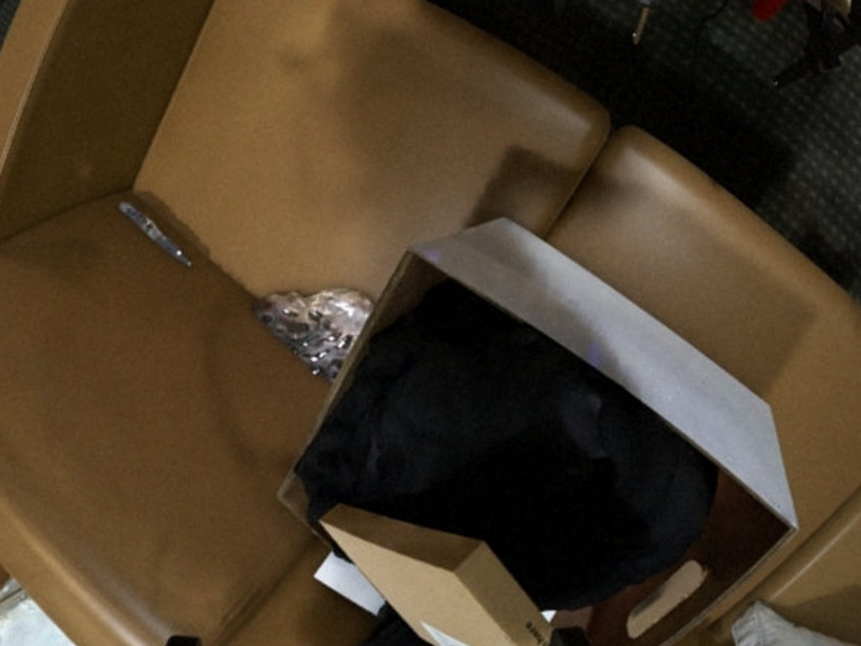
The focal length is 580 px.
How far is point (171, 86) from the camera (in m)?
0.86
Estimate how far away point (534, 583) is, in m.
0.38
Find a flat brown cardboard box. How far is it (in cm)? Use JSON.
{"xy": [398, 561], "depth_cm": 34.4}
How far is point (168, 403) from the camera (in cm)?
64.0
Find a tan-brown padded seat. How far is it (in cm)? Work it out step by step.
Location: (356, 161)
Edges: (297, 294), (440, 9)
Apparent size = sqrt((440 - 297)^2 + (294 - 9)^2) = 319 px
True size: about 42.4 cm
Depth = focal length * true size / apparent size = 580 * 42.4 / 319 = 77.1 cm
